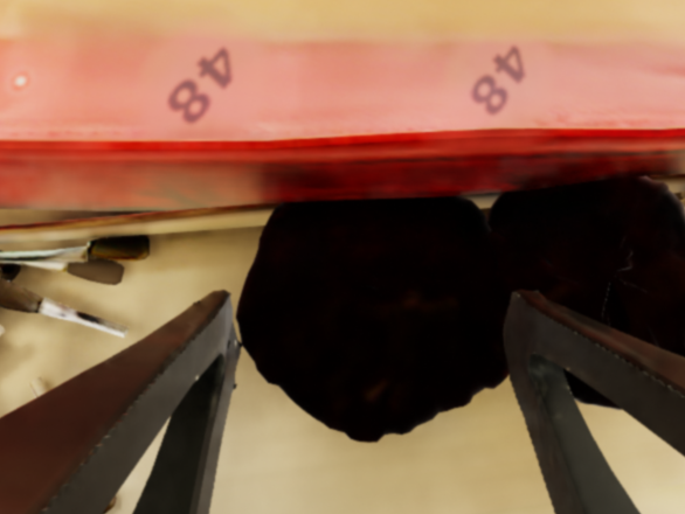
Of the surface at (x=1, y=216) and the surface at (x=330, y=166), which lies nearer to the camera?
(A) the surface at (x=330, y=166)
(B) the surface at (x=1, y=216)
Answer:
A
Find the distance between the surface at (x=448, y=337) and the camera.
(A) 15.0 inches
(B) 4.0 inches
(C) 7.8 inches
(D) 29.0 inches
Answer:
B
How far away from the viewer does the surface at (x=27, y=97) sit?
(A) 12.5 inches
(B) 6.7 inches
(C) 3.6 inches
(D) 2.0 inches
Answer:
C
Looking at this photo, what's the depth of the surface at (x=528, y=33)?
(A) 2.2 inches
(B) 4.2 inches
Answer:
B
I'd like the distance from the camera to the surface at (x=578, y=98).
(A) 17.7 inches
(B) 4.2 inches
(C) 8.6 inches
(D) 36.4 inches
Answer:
B
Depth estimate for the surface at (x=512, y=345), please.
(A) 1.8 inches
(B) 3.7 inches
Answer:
B
